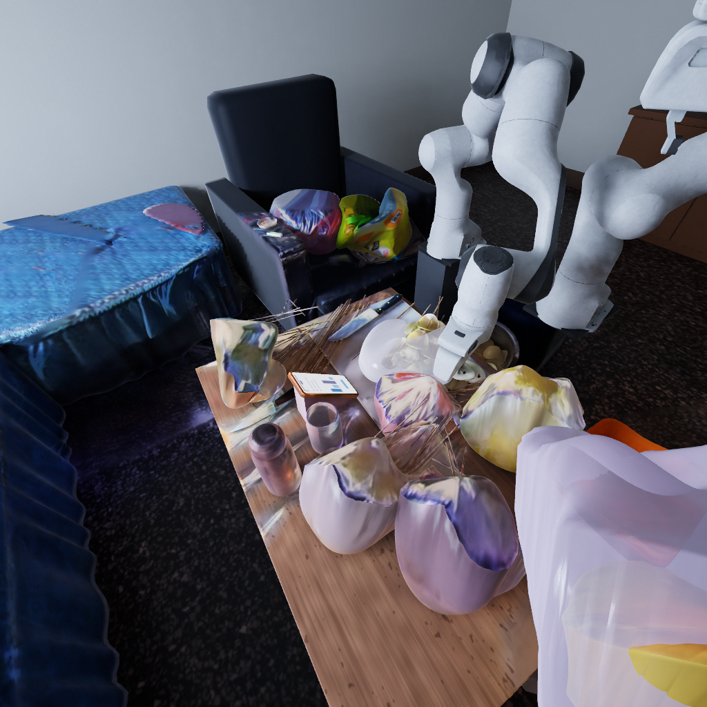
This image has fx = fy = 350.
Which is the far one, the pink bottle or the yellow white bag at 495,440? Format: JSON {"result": "yellow white bag"}
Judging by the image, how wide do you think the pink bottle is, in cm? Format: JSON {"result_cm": 7.1}
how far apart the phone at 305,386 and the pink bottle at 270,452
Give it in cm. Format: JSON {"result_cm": 18.7}
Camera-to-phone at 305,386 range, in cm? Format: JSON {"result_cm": 74.4}
